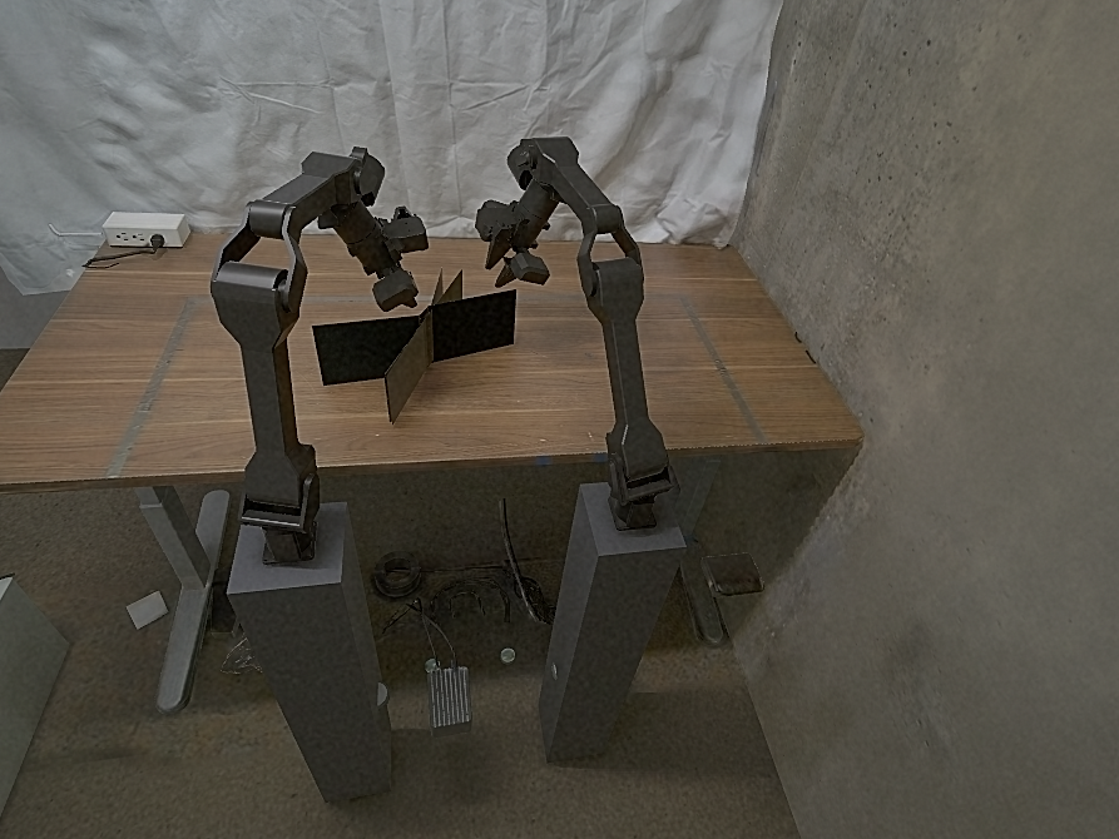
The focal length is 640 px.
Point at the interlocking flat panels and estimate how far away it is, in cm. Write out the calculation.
Position in the image: (485, 323)
Edges: (329, 385), (516, 300)
Size in the image = √((516 − 329)² + (385 − 300)²) = 205 px
Actual size ≈ 37.2 cm
Depth = focal length × actual size ÷ size in the image = 640 × 37.2 ÷ 205 = 116.1 cm
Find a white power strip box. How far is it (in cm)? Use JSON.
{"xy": [167, 227], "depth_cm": 134.4}
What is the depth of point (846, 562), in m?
1.293
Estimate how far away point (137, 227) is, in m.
1.330
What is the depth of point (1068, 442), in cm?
82.9
